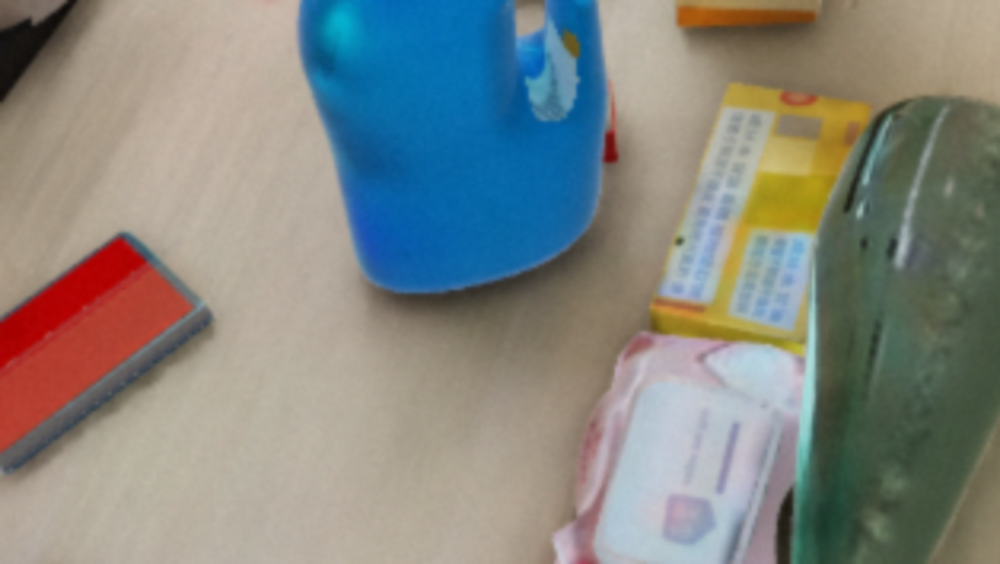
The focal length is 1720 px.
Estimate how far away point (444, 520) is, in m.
0.760
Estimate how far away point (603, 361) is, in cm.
80.1
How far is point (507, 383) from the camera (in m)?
0.801
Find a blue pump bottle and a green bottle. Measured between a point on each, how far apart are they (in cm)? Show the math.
Blue pump bottle: at (441, 109), depth ≈ 73.1 cm
Green bottle: at (941, 339), depth ≈ 68.3 cm
Difference across the image ≈ 22.0 cm
Depth difference = 73.1 - 68.3 = 4.8 cm
Straight-line distance = √(difference across the image² + depth difference²) = √(22.0² + 4.8²) = 22.5 cm
